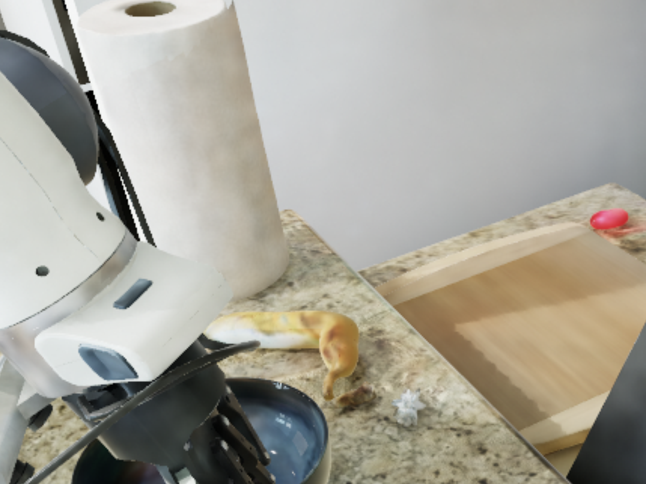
(1) What's the camera depth reading for the spot at [470, 333] (inches)? No need to be exact.
Solution: 45 in
(2) From where this photo was taken, how far away is the spot at [319, 362] (inches)? No need to be exact.
Solution: 39 in
(3) How far into the scene is the spot at [502, 278], counting from the camera (inches)? No need to be exact.
Solution: 48 in
(4) Measure the spot at [502, 278] to the spot at [243, 150], straight line. Use inches. No need to be exact.
Solution: 14 in
(5) Give the depth of the spot at [288, 134] relative to the camera. Use inches. No need to be exact.
Solution: 101 in
(6) How far back from the lens is the spot at [243, 150] (inches)? No need to be exact.
Solution: 42 in
(7) how far the spot at [137, 474] from the spot at [470, 333]
Use inches. No need to be exact.
Solution: 17 in
